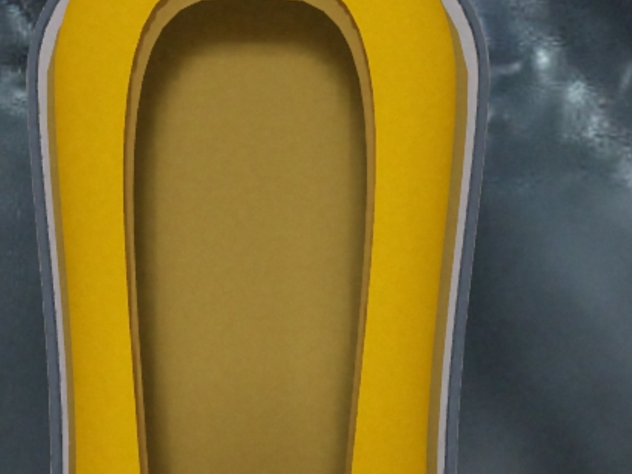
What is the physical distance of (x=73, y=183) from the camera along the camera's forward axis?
155 mm

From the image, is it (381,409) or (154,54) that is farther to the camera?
(154,54)

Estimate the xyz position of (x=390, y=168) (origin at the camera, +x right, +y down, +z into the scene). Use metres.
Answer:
(0.009, -0.009, 0.151)

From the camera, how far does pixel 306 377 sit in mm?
166

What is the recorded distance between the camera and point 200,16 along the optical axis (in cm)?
18.1

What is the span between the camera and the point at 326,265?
0.558 feet

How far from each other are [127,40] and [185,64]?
0.025m

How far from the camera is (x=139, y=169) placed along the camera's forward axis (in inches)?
6.85

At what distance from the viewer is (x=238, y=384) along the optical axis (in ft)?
0.542

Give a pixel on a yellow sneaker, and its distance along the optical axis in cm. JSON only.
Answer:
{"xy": [194, 208], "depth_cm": 17.2}

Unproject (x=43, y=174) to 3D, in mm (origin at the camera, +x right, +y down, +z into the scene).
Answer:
(-40, -9, 176)

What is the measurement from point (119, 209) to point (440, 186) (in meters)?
0.043

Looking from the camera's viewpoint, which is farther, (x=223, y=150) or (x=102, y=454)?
(x=223, y=150)

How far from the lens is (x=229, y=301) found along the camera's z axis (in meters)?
0.169

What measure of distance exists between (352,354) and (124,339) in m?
0.036

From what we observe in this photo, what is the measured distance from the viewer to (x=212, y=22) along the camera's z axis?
0.593ft

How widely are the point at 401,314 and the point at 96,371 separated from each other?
38 mm
